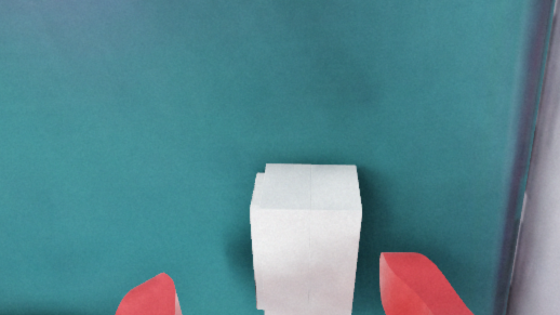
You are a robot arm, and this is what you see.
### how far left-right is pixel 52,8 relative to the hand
left 4.4 cm

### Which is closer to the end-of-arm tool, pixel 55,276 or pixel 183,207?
pixel 183,207

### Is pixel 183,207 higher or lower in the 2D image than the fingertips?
higher

